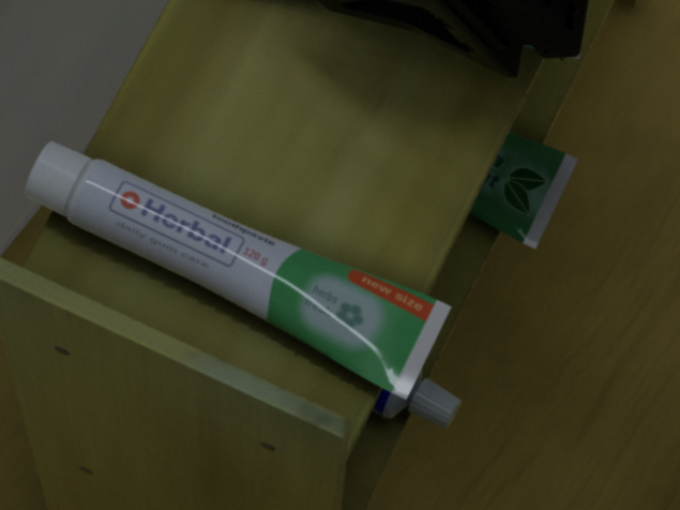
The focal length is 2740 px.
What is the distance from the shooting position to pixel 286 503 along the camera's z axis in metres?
1.139

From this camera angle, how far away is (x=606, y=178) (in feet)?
4.893

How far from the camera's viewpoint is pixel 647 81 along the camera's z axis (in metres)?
1.512

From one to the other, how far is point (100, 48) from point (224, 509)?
11.25 inches

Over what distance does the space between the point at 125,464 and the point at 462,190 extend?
0.683 ft

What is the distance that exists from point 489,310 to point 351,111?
0.361 metres

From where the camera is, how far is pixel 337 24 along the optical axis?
1135 millimetres

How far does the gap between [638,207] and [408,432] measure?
0.590ft

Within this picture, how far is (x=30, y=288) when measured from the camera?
3.397ft

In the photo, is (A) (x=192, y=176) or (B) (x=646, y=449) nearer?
(A) (x=192, y=176)

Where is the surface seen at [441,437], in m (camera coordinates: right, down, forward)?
(0.053, 0.096, 1.438)

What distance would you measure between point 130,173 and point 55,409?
13.8 centimetres

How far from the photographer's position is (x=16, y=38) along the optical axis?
1.257 metres

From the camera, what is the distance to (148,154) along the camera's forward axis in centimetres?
111.1

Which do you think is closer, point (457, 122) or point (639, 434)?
point (457, 122)

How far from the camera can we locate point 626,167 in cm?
149.4

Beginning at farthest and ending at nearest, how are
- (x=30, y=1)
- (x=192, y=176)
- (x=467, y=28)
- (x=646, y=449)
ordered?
(x=646, y=449) > (x=30, y=1) > (x=192, y=176) > (x=467, y=28)

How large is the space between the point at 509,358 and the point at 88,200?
0.430 m

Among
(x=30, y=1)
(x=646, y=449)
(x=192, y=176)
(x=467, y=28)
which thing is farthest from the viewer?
(x=646, y=449)

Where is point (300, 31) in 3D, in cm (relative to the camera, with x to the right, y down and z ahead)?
(-1.6, -9.2, 113.3)

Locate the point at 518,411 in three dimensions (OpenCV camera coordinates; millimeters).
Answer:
(94, 83, 1444)

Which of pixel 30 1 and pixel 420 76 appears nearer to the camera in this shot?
pixel 420 76

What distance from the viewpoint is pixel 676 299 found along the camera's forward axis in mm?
1468
